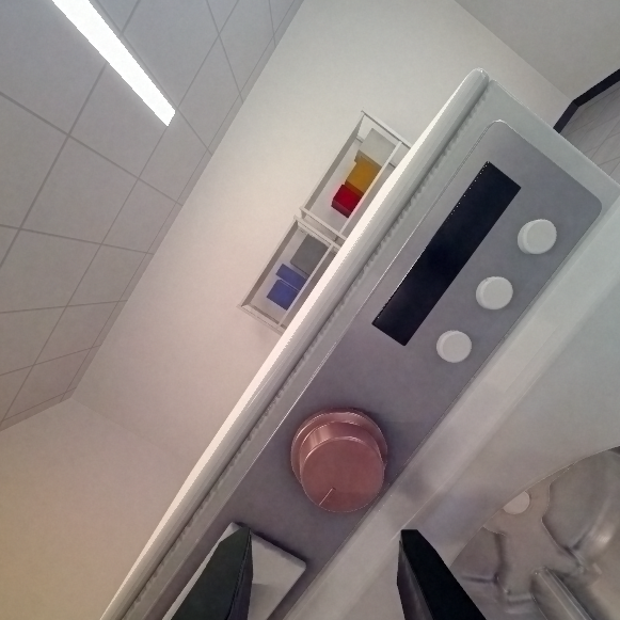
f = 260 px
depth at the spot at 330,351: 5.1 in
the washing machine dial at pixel 358,449 depth from viewpoint: 4.5 in
depth to the spot at 150,607: 5.8 in
the spot at 404,475 observed depth: 5.5 in
camera depth of the spot at 552,199: 4.8 in
distance from the spot at 519,456 to the washing machine dial at pixel 358,449: 3.1 in
the spot at 238,504 to the spot at 404,475 dist: 3.6 in
